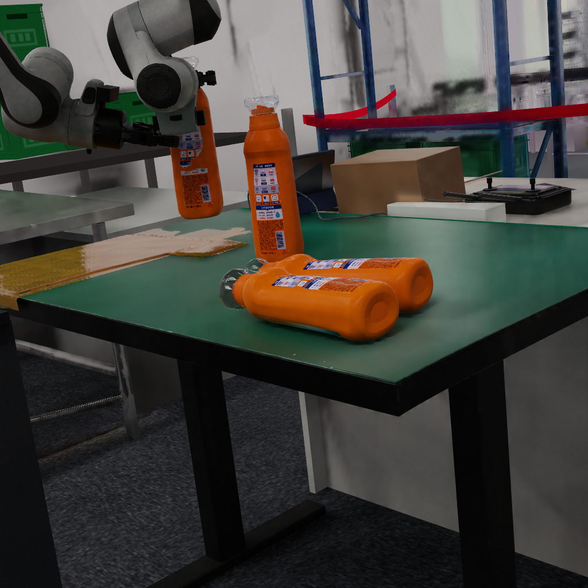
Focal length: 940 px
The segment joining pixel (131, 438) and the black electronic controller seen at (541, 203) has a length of 1.66 meters.
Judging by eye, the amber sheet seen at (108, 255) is 1.98 meters from the camera.
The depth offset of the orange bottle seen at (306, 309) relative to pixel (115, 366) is -1.78 meters.
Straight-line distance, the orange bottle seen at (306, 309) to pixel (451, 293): 0.27 meters.
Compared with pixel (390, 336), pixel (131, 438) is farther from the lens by 1.85 meters.
